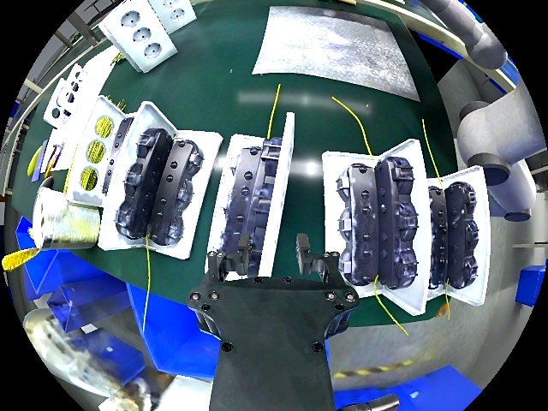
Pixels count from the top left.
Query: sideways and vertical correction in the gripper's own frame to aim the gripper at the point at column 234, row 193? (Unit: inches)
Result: left: 1.7 inches; up: 0.7 inches
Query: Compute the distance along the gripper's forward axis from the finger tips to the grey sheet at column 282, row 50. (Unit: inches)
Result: 8.9 inches
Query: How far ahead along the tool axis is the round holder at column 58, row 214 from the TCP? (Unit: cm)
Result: 1.1 centimeters
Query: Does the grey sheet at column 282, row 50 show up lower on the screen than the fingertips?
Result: no
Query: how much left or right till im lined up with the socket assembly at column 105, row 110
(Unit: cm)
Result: left: 29.8 centimeters
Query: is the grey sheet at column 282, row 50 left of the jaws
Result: no
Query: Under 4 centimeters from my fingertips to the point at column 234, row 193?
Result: no
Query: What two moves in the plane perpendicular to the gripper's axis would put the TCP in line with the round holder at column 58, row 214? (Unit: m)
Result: left: 0.324 meters; up: 0.015 meters
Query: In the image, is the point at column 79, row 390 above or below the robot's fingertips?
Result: below
